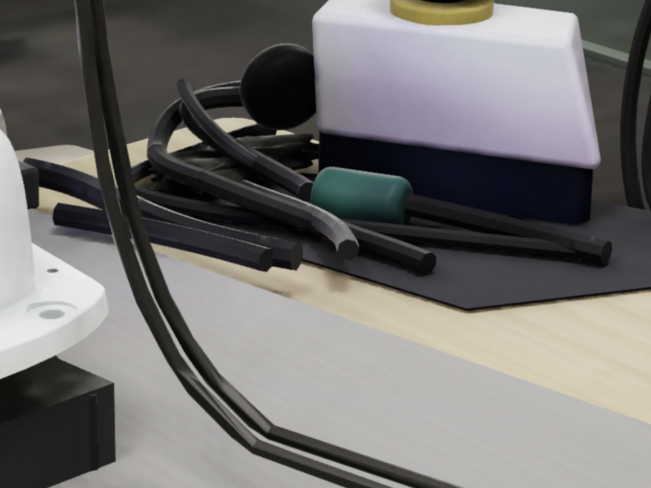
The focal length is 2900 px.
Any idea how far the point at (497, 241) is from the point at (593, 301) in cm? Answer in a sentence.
distance from the point at (497, 241) to the point at (593, 301) is roughly 5.8 centimetres

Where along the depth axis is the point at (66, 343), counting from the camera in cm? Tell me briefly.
The depth of the point at (66, 343) is 94.0 centimetres.

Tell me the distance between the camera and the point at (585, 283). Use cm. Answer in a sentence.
Measured from the camera, the point at (585, 283) is 115.6 centimetres away.

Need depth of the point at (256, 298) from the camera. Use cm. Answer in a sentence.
The z-distance from the camera to the point at (256, 298) is 111.4 centimetres.

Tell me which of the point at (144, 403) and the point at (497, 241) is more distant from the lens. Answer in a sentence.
Between the point at (144, 403) and the point at (497, 241), the more distant from the lens is the point at (497, 241).

